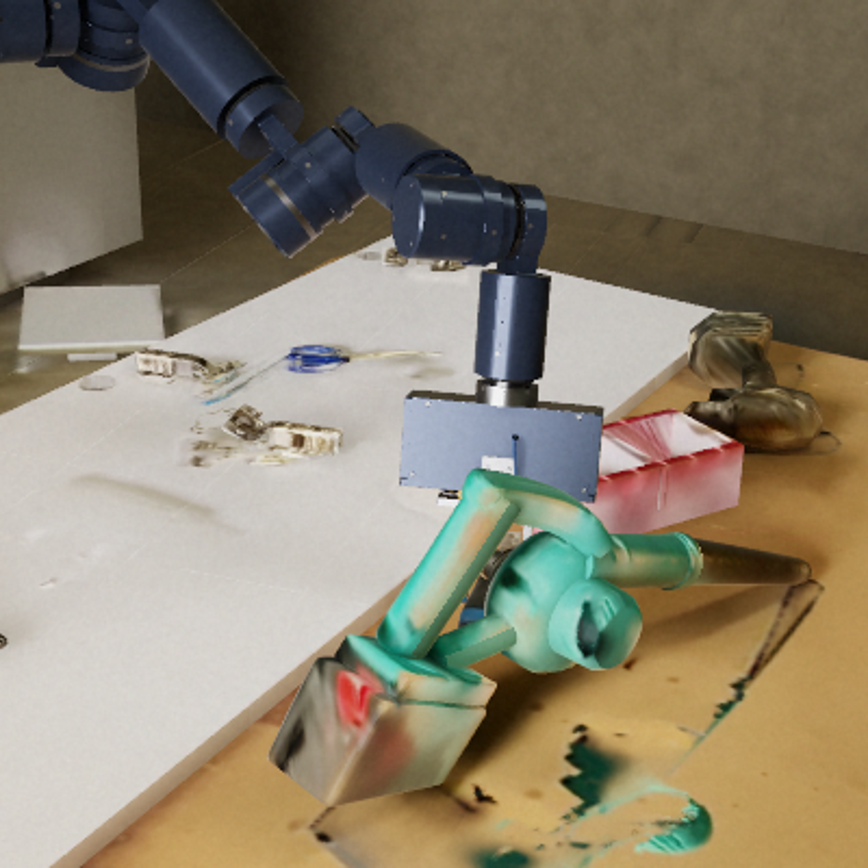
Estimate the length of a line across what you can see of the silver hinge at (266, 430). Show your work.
Real size ≈ 11.2 cm
Endpoints: (227, 420), (338, 449)
Size in the image = sqrt((338 - 227)^2 + (449 - 420)^2) = 115 px
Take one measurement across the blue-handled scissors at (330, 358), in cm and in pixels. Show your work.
Real size ≈ 12.9 cm
Endpoints: (288, 358), (405, 358)
Size in the image = 405 - 288 = 117 px
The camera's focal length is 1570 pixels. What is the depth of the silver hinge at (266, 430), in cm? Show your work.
Depth = focal length * real size / size in the image = 1570 * 11.2 / 115 = 152.9 cm
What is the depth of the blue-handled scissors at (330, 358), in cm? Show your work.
Depth = focal length * real size / size in the image = 1570 * 12.9 / 117 = 173.1 cm
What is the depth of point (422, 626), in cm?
105.5
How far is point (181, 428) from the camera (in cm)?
157.4
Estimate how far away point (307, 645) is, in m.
1.24
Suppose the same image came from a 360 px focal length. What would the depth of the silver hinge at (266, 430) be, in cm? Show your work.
Depth = focal length * real size / size in the image = 360 * 11.2 / 115 = 35.1 cm
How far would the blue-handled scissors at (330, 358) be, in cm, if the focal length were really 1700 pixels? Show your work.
Depth = focal length * real size / size in the image = 1700 * 12.9 / 117 = 187.4 cm
